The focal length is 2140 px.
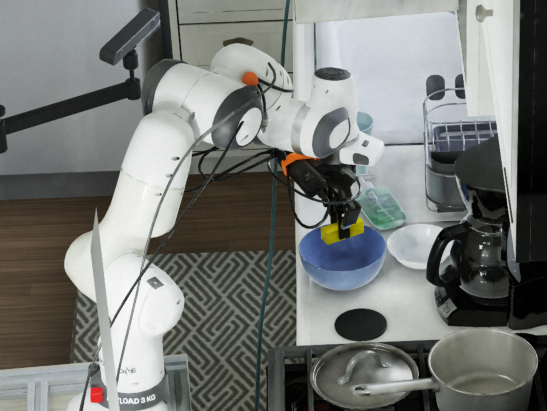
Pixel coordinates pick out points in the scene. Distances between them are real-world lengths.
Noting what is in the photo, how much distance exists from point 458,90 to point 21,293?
5.553ft

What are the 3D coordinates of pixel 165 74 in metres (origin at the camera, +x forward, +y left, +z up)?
(3.567, 0.180, 0.218)

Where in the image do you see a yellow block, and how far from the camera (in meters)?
(326,237), 4.112 meters

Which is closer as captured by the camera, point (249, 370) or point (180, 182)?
point (180, 182)

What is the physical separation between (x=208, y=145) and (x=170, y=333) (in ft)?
2.365

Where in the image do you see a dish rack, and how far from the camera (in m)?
(440, 183), 4.257 m

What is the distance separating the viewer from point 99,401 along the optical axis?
3684mm

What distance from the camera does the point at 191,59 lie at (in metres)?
5.935

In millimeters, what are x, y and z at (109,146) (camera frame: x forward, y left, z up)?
(6028, 461, 166)

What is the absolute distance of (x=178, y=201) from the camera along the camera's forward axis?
353.3 centimetres

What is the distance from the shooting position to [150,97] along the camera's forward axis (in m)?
3.560

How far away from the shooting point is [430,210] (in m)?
4.340

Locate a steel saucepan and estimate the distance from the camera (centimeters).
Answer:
(462, 375), 384.2 centimeters

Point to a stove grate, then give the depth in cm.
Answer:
(278, 358), 393.0 cm

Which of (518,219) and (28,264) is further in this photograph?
(28,264)

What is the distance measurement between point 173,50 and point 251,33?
224mm

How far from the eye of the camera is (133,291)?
3.510m

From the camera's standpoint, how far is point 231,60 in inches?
141.57

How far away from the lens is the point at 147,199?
3.500m

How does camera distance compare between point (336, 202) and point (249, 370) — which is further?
point (249, 370)

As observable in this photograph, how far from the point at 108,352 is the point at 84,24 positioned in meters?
3.029
